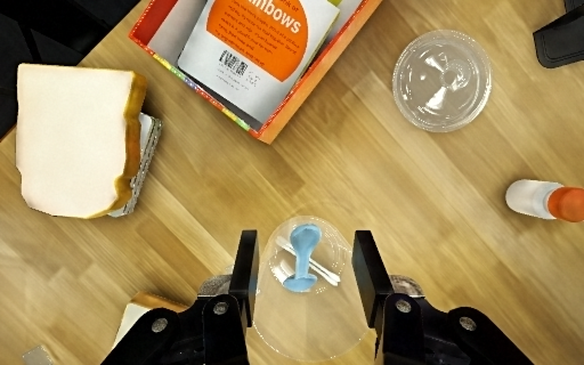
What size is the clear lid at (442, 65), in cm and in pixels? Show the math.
Real size ~ 9.3 cm
Edge pixels: (442, 29), (442, 132)
Size in the image = 132 - 29 = 103 px
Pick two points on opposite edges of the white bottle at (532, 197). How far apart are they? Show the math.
Real size ~ 3.0 cm
Edge pixels: (529, 214), (537, 181)
Size in the image = sqrt((537 - 529)**2 + (214 - 181)**2) = 34 px
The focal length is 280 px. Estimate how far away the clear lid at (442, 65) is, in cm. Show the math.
Distance = focal length * real size / size in the image = 280 * 9.3 / 103 = 25.3 cm
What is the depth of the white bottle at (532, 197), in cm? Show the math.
Distance = focal length * real size / size in the image = 280 * 3.0 / 34 = 24.7 cm
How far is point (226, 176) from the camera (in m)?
0.282
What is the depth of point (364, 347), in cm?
29.8
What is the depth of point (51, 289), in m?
0.293
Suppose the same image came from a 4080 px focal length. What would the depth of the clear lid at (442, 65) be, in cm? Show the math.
Distance = focal length * real size / size in the image = 4080 * 9.3 / 103 = 368.4 cm
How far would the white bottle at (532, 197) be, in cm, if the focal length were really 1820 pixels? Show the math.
Distance = focal length * real size / size in the image = 1820 * 3.0 / 34 = 160.6 cm
